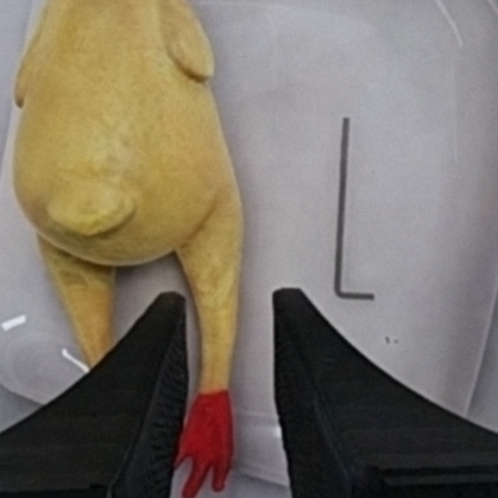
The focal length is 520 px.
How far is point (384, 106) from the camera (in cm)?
22.7
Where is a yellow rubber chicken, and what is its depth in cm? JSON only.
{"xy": [93, 151], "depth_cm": 17.2}
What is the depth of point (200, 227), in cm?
21.2
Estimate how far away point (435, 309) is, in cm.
21.4
